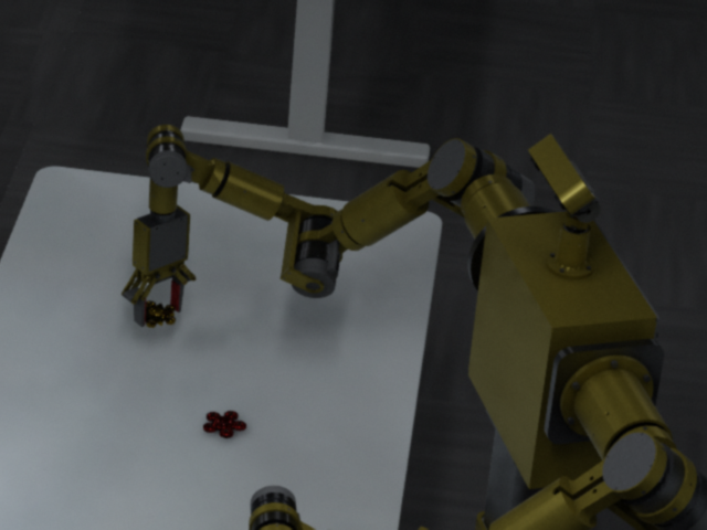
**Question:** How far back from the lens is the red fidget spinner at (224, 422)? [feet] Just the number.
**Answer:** 14.3

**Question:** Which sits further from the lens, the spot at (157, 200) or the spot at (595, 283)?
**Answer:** spot at (157, 200)

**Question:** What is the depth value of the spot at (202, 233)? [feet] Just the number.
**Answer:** 16.0

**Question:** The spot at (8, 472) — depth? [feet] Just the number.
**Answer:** 13.9

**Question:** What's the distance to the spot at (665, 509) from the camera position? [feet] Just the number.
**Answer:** 11.4

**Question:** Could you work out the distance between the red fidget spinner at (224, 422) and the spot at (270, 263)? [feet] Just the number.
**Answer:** 1.7

